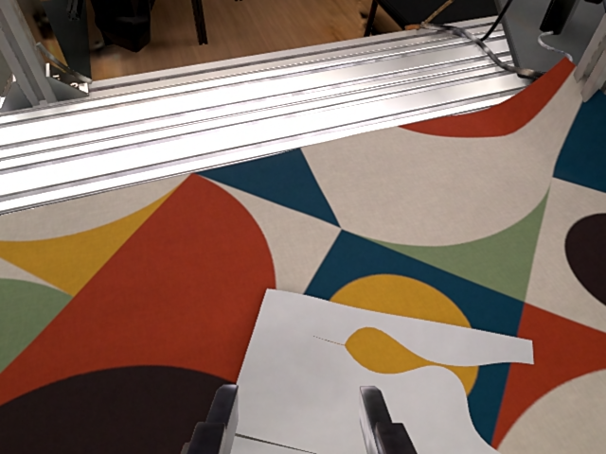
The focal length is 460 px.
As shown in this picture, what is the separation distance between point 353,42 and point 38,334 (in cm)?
52.9

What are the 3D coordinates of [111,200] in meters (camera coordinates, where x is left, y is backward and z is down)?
(0.185, -0.444, -0.026)

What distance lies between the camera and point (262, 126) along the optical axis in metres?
0.52

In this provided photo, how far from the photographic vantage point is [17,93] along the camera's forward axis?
0.52 metres

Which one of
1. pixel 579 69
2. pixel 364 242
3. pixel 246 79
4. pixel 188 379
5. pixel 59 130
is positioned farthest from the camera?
pixel 246 79

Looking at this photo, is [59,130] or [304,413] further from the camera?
[59,130]

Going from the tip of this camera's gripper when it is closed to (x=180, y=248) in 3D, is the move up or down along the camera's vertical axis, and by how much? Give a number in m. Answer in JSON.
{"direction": "up", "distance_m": 0.062}

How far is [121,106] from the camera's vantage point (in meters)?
0.55

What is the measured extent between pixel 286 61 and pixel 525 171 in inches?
12.92

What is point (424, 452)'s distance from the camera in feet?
0.99

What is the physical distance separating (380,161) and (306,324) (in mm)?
209

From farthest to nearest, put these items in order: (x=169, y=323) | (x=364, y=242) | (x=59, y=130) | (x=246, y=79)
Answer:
(x=246, y=79) → (x=59, y=130) → (x=364, y=242) → (x=169, y=323)

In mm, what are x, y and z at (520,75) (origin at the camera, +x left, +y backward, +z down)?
(-277, -588, -194)

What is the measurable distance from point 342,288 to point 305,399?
0.329ft

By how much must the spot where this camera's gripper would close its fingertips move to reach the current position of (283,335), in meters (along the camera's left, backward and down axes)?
(0.013, -0.133, 0.000)

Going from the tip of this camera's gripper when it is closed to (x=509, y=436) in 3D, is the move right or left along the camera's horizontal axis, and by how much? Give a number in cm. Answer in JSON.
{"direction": "right", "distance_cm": 14.1}

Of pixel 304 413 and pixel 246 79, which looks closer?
pixel 304 413

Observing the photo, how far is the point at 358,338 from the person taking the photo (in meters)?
0.36

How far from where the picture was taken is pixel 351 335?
357 millimetres

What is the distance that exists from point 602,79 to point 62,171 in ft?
1.80

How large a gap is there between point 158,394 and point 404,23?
4.188 feet

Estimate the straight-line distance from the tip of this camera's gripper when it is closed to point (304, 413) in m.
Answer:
0.11

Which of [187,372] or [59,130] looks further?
[59,130]

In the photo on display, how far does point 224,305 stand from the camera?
0.37 meters

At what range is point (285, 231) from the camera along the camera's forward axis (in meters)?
0.42

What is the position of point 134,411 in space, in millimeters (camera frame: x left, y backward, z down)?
(116, -317, 127)

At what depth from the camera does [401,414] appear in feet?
1.04
